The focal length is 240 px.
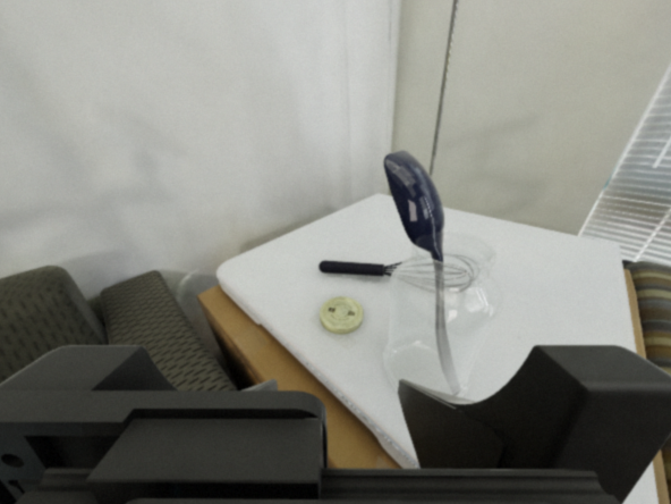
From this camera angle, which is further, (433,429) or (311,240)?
(311,240)

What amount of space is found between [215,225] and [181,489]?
716 millimetres

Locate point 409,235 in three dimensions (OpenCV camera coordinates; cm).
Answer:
(5.6, -1.4, 18.1)

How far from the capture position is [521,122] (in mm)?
795

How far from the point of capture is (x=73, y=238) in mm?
465

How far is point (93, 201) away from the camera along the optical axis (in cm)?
46.7

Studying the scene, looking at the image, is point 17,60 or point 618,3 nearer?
point 17,60

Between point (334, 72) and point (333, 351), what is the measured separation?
34.12 inches

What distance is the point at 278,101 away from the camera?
2.186ft

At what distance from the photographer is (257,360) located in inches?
13.60

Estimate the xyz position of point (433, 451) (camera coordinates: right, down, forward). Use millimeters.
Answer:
(40, 81, 100)

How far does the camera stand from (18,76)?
1.171ft

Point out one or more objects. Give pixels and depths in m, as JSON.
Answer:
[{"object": "whisk", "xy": [337, 268], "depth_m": 0.427}, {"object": "gold jar lid", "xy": [334, 318], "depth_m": 0.340}, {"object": "dark blue spoon", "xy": [400, 174], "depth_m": 0.174}]

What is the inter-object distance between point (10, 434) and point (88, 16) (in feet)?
2.183

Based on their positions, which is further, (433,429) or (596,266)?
(596,266)

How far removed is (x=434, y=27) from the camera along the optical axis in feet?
2.772

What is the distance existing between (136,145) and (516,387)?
0.679 meters

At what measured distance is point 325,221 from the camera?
25.63 inches
